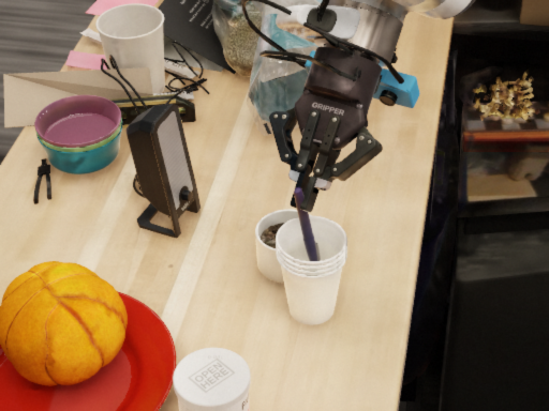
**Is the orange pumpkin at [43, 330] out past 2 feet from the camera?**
yes

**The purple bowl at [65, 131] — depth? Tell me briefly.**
The camera is 5.1 feet from the purple bowl at [65, 131].

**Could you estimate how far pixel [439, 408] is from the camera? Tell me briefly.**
Roughly 8.1 feet.

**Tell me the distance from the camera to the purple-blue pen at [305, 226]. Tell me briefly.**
Roughly 4.0 feet from the viewpoint.

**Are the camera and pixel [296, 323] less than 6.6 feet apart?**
yes

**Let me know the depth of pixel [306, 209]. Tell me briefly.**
Pixel [306, 209] sits about 3.9 feet away.

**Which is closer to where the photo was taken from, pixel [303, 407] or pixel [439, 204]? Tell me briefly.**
I'd say pixel [303, 407].

